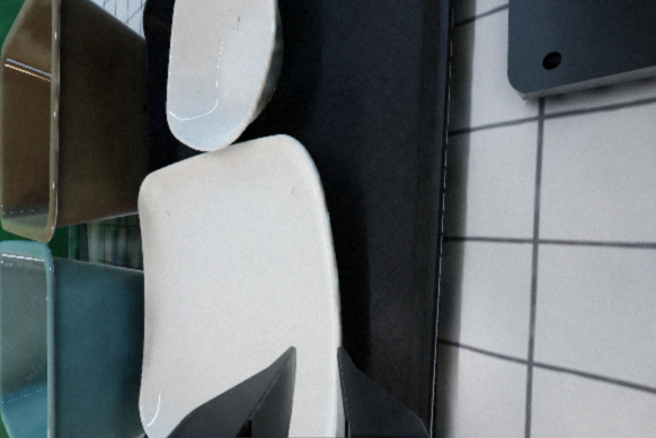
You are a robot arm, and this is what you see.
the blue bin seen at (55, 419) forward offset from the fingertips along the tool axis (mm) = 124
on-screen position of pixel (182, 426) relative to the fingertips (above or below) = below
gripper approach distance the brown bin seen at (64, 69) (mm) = 121
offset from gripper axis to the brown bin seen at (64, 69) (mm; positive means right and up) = -210, 191
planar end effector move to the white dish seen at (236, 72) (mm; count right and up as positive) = -66, 176
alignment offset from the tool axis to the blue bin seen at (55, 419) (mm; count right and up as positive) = -221, -90
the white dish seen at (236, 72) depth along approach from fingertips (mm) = 94
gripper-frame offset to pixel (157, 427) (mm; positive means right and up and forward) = -148, -106, 141
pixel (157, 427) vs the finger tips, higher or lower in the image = lower
